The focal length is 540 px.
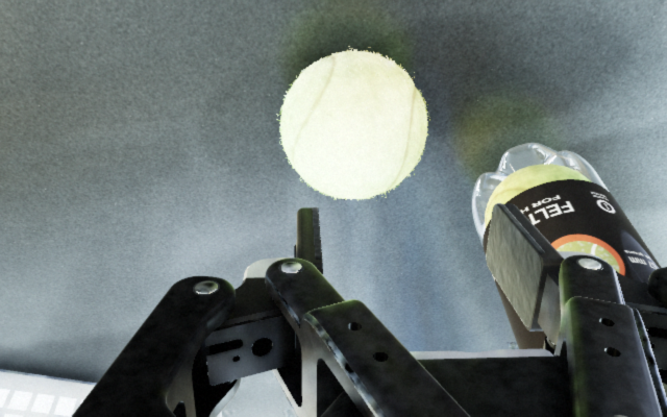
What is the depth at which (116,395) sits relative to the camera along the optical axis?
8.6 cm

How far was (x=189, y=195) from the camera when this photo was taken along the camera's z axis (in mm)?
322

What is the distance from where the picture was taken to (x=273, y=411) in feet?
1.606

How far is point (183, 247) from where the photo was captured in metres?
0.350

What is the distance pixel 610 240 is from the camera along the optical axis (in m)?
0.237

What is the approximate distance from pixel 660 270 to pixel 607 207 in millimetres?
143

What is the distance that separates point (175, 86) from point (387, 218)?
0.486ft

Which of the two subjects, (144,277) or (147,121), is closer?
(147,121)

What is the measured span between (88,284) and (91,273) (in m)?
0.011

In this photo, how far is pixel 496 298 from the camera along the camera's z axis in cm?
40.0

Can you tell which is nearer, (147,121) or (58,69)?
(58,69)

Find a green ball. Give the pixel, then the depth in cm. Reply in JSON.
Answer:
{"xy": [354, 141], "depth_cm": 22.4}

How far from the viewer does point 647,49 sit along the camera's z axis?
0.274m

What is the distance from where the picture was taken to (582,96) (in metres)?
0.290

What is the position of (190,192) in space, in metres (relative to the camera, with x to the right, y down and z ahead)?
(-0.084, -0.010, 0.320)

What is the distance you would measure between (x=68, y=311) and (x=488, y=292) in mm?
300

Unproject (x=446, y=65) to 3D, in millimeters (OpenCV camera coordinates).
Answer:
(57, -72, 275)
